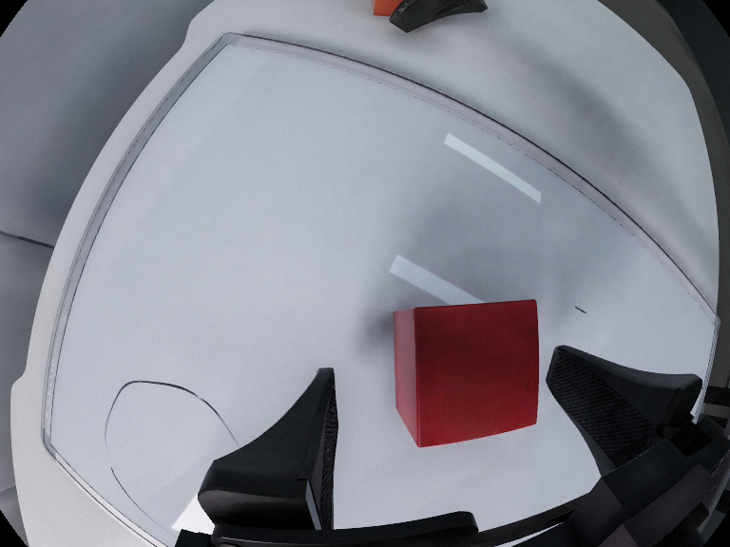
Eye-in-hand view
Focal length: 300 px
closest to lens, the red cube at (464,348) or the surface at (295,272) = The red cube at (464,348)
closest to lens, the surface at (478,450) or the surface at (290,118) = The surface at (478,450)
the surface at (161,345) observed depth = 0.138 m
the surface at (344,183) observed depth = 0.155 m
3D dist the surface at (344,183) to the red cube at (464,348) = 0.105 m
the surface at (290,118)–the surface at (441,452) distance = 0.209 m
